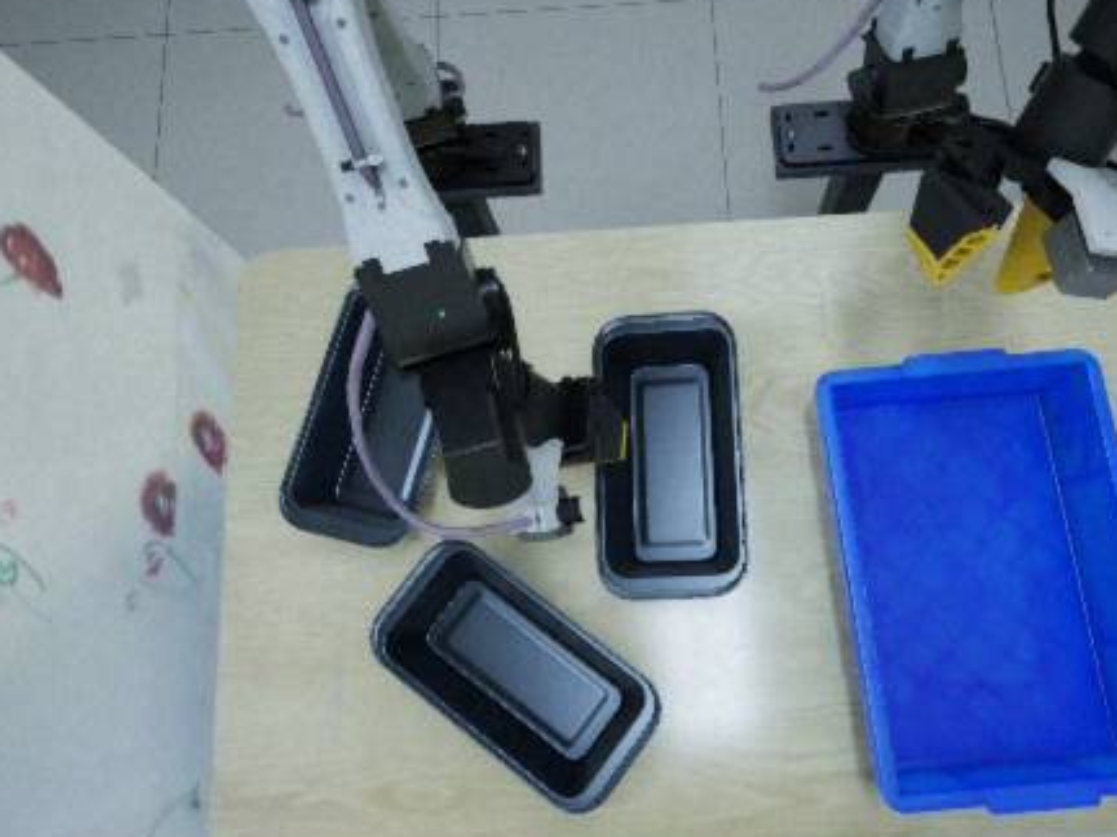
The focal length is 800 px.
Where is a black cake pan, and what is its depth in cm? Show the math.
Position in the image: (645, 536)
Edge pixels: (659, 312), (674, 599)
Size in the image = √((674 − 659)² + (599 − 312)²) = 287 px
Physical size ≈ 25.6 cm
Distance = focal length × physical size / size in the image = 800 × 25.6 / 287 = 71.4 cm
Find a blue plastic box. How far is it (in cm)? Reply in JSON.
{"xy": [1051, 605], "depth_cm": 74.8}
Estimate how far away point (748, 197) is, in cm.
165.5
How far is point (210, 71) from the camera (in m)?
1.747
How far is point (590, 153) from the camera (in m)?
1.684
